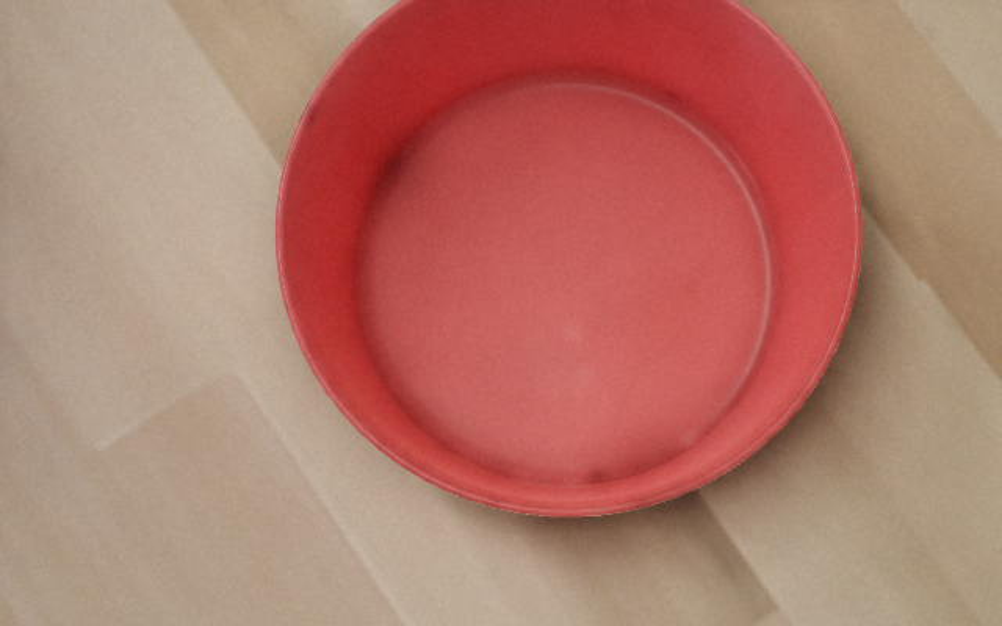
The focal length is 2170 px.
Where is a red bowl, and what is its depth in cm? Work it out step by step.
Position in the image: (656, 204)
Opposite edges: (275, 258), (860, 258)
Size in pixels = 860 - 275 = 585 px
Real size ≈ 11.8 cm
Distance = focal length × real size / size in pixels = 2170 × 11.8 / 585 = 43.8 cm
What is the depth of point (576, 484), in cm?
46.5
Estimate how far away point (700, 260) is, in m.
0.477
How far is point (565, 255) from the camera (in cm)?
47.8
